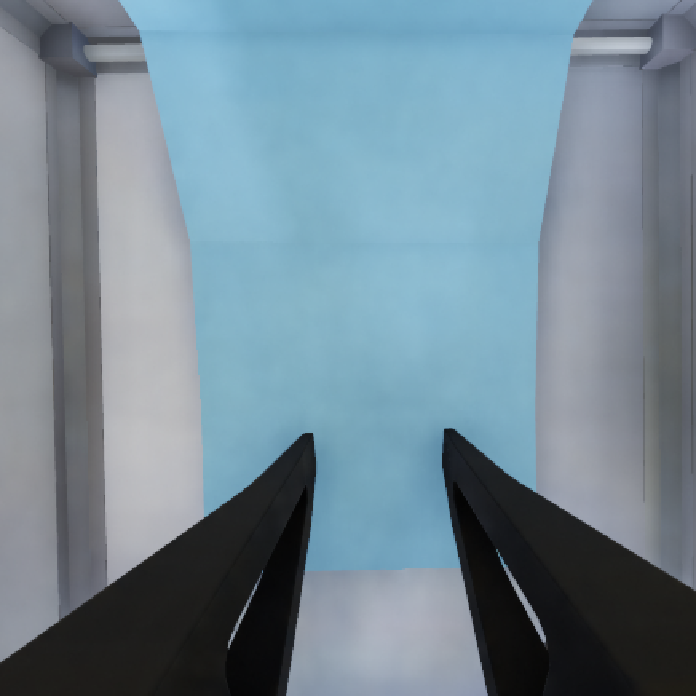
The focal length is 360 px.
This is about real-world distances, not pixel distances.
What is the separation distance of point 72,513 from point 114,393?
0.125 feet

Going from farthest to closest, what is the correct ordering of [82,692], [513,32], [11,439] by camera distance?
[11,439] > [513,32] > [82,692]

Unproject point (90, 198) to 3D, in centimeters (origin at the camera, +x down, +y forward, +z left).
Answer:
(-4.9, 11.4, 8.0)

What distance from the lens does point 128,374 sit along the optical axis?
4.79 inches

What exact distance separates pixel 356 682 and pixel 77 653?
0.117m

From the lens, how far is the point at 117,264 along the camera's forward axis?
117 millimetres

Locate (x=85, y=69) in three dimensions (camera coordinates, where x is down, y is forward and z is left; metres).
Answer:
(-0.086, 0.104, 0.079)

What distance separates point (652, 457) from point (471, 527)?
6.8 cm

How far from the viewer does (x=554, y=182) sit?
103 millimetres

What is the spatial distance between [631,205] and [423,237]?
68 mm

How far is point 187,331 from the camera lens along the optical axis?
11.8cm

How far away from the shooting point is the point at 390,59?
0.079m

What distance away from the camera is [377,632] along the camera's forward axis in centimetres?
12.8

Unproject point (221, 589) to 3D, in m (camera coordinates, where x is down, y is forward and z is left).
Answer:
(0.031, 0.054, 0.016)

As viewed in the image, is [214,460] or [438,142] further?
[214,460]

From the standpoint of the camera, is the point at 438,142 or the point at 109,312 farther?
the point at 109,312

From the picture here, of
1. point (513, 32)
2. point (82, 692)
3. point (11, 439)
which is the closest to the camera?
point (82, 692)

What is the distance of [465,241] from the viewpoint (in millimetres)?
102

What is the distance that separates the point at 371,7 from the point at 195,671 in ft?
0.386

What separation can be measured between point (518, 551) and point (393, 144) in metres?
0.093

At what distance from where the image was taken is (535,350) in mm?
108

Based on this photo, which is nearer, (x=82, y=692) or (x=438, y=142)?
(x=82, y=692)

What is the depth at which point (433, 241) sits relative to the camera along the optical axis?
10.2cm
